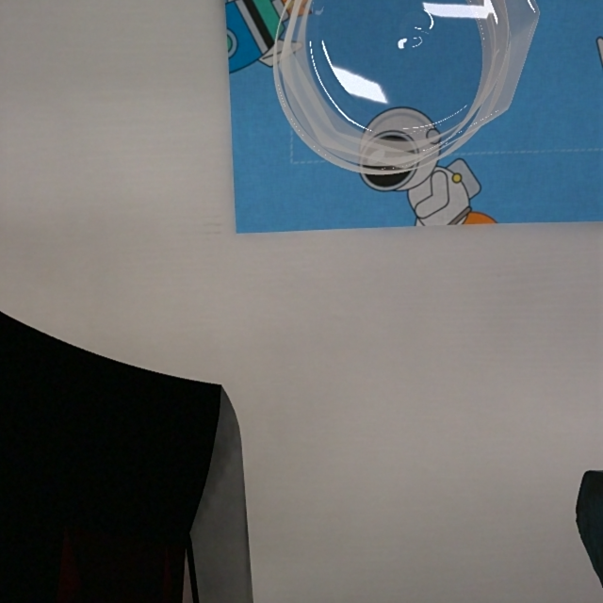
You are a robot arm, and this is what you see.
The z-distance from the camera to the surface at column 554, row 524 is 319 millimetres.
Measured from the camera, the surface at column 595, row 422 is 309 millimetres away.
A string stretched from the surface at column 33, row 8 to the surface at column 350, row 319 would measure 175 millimetres.
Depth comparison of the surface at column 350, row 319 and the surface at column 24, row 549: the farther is the surface at column 350, row 319.
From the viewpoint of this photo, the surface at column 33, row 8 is 275 millimetres away.
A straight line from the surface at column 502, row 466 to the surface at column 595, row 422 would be 44 millimetres long.
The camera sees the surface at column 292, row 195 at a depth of 288 millimetres.
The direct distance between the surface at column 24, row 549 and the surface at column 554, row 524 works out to 335 millimetres.
